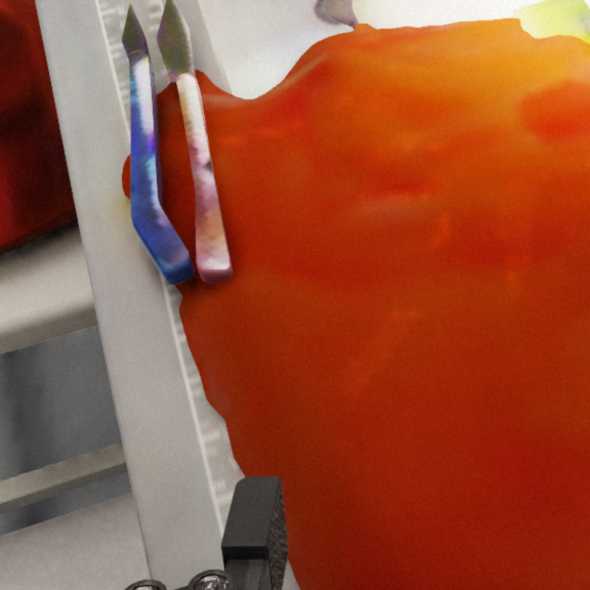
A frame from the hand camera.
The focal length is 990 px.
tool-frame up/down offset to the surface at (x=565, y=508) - down 3.7 centimetres
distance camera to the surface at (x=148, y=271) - 32.1 centimetres
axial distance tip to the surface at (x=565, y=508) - 4.5 centimetres
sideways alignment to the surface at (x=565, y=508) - right 2.4 centimetres
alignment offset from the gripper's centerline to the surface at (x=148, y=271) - left 9.9 centimetres and down 2.6 centimetres
